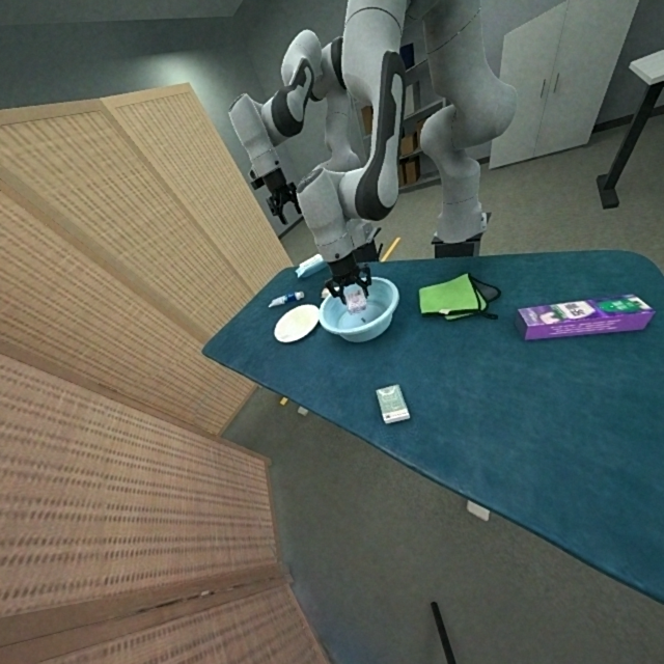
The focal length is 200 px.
The real-world distance between the purple toothpaste box located at 606,317 and the white round plate located at 288,327 is approximately 33 in.
The image puts the green towel at a depth of 23 in.
From the image, the width of the purple toothpaste box located at 606,317 is estimated at 3 in.
Comparing the purple toothpaste box located at 606,317 and the white round plate, the smaller distance from the camera belongs to the purple toothpaste box.
Along the camera's viewing axis, the thin black pole is 26 in out.
Straight-line distance, the green towel located at 465,289 to the thin black pole located at 439,621: 42 in.
